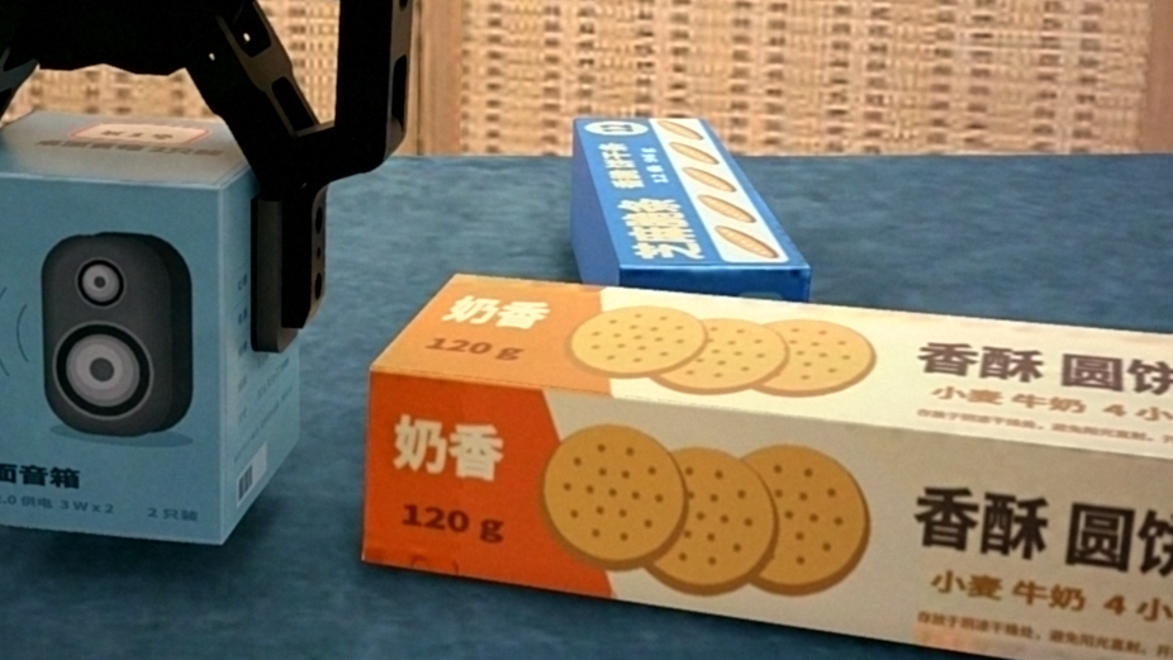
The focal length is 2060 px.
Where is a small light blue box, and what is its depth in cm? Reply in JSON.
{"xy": [94, 321], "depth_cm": 46.2}
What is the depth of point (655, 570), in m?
0.47
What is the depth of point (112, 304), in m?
0.46
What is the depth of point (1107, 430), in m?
0.44
